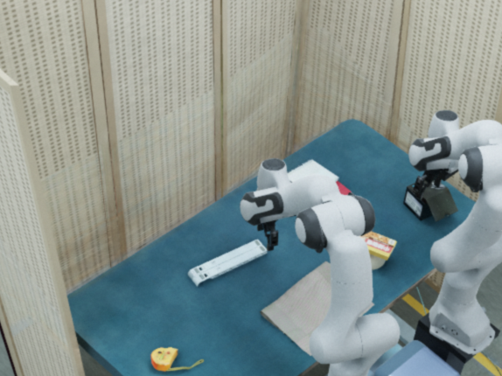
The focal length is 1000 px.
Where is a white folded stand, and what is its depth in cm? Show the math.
Location: (215, 268)
Endpoints: (191, 279), (263, 245)
Span in pixels = √((263 − 191)² + (279 − 245)²) = 80 px
Actual span ≈ 27.7 cm
Distance = focal length × actual span / span in pixels = 1000 × 27.7 / 80 = 346.2 cm
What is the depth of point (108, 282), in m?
3.24
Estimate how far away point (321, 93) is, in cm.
405.2
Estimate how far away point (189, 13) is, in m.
3.23
